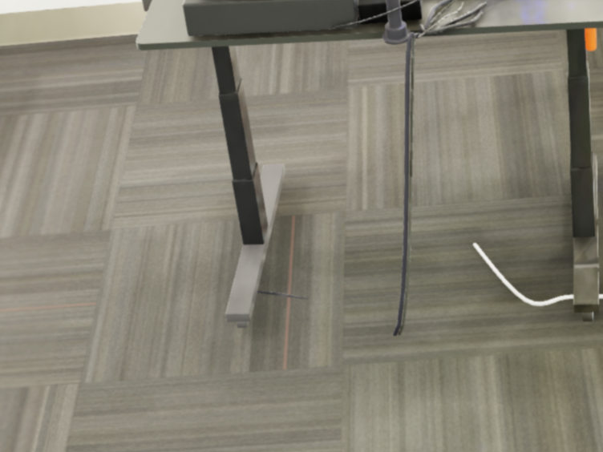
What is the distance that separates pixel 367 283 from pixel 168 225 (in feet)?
1.969

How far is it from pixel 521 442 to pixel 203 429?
701 mm

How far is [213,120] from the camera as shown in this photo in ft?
16.302

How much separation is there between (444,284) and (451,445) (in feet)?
1.858

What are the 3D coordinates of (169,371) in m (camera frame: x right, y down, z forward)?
(-0.305, 0.336, 4.092)

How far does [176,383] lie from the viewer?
13.299 feet

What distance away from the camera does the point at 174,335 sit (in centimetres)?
419.9

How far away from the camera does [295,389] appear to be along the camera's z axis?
13.090ft

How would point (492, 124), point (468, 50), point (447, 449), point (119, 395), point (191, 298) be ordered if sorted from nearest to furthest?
point (447, 449) < point (119, 395) < point (191, 298) < point (492, 124) < point (468, 50)

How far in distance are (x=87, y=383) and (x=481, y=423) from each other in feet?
3.029

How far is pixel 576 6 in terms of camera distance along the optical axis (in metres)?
3.638

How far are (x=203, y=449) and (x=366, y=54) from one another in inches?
66.70

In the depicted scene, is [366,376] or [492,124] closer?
[366,376]

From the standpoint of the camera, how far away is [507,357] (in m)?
3.995

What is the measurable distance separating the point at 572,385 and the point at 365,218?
83.4 cm

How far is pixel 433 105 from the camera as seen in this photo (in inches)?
192.93

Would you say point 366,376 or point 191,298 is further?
point 191,298

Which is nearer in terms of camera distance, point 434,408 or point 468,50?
point 434,408

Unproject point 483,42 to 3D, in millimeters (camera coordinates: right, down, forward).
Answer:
(529, -534, 5148)

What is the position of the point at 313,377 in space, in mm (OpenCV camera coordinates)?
(26, 343, 4017)

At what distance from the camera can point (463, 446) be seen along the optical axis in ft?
12.382

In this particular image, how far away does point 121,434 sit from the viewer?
3.932 m

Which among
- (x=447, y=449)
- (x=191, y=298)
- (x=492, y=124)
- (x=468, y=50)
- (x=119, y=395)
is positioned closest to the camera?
(x=447, y=449)
